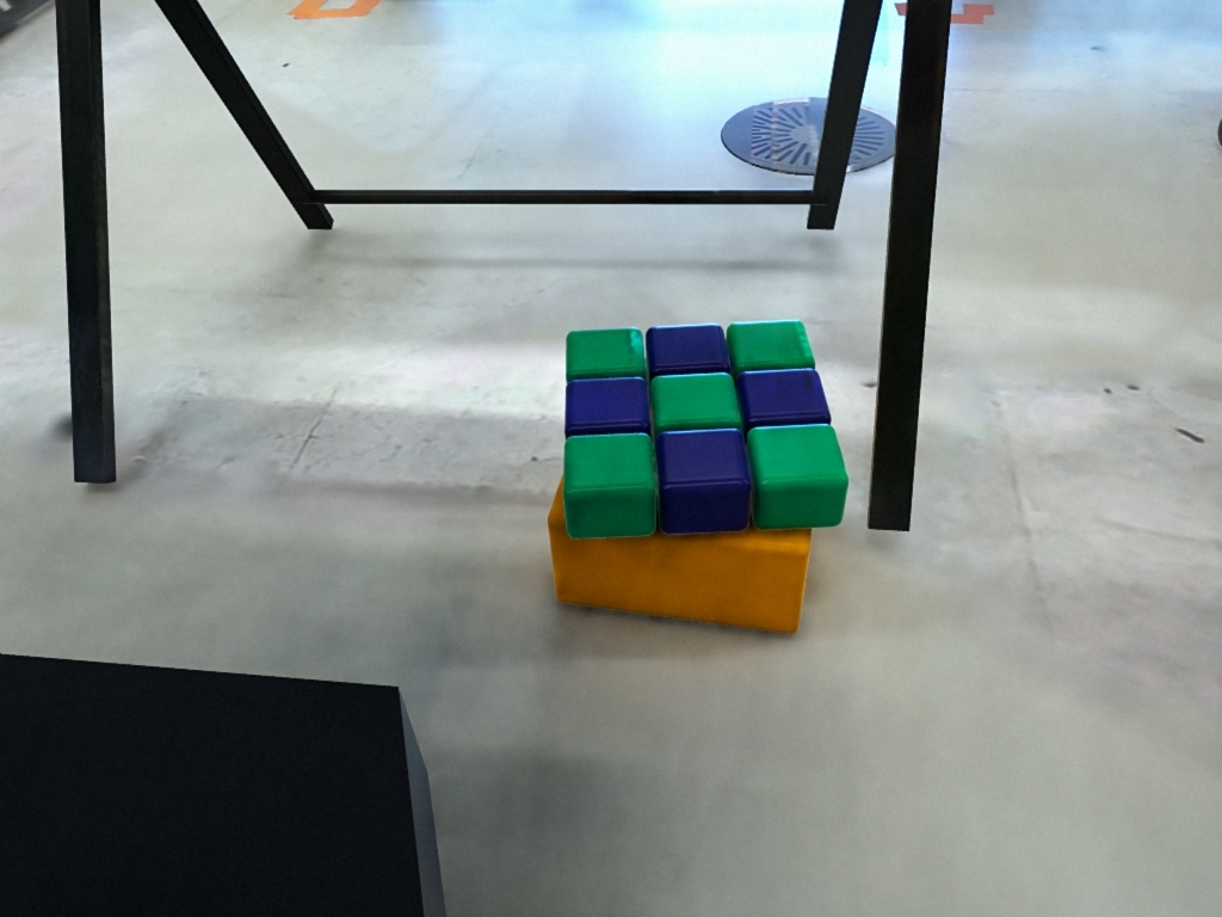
What's the actual width of the block? 18.3 centimetres
How far from the camera would you say the block is? 62.7 centimetres
